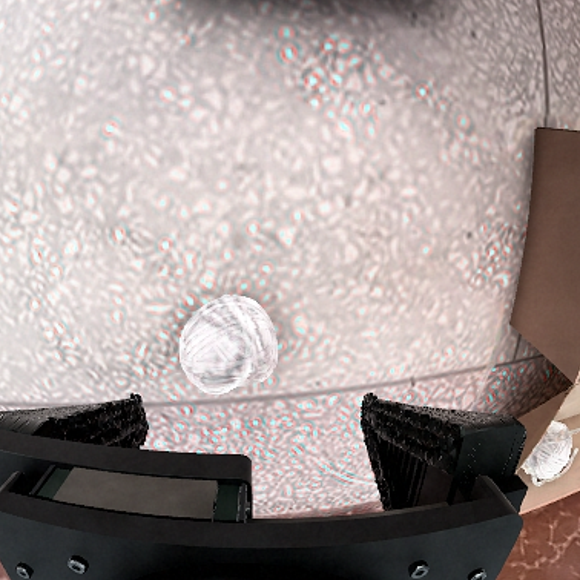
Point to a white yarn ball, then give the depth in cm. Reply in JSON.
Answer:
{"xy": [240, 356], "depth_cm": 25.3}

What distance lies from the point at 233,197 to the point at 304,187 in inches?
2.08

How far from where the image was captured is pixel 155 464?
6.8 cm

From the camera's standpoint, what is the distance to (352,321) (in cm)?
33.1

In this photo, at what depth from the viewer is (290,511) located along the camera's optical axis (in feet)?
1.419

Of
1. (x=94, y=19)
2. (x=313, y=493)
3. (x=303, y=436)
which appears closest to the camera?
(x=94, y=19)

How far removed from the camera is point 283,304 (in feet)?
1.044

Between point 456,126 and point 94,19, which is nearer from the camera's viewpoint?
point 94,19

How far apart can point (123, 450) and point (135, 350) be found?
27.1cm

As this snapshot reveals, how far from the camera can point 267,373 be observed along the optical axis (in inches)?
10.50

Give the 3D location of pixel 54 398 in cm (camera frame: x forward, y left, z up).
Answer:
(33.5, 23.8, -11.2)

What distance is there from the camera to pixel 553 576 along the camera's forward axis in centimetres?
29.4

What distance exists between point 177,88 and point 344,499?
47.0cm

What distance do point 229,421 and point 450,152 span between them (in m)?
0.313

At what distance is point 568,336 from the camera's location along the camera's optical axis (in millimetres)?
265

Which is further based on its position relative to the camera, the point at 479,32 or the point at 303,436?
the point at 303,436

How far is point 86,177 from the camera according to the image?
0.259 meters

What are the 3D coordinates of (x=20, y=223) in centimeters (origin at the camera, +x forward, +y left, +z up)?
(26.5, 22.2, 5.6)
